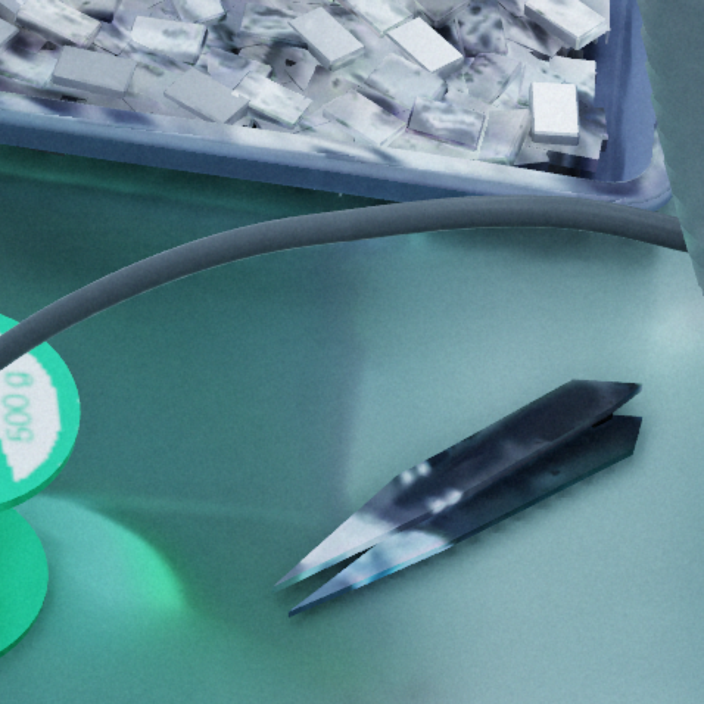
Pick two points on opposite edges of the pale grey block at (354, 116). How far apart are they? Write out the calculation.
Real span ≈ 1.9 cm
Opposite edges: (333, 102), (393, 141)
Apparent span = √((393 − 333)² + (141 − 102)²) = 72 px
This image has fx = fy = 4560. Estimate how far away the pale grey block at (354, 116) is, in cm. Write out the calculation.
Depth = focal length × real span / apparent span = 4560 × 1.9 / 72 = 120.3 cm
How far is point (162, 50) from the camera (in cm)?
116.8
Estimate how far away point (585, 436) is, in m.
1.110
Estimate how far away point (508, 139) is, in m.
1.150
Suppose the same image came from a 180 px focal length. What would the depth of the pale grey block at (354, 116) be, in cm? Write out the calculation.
Depth = focal length × real span / apparent span = 180 × 1.9 / 72 = 4.8 cm
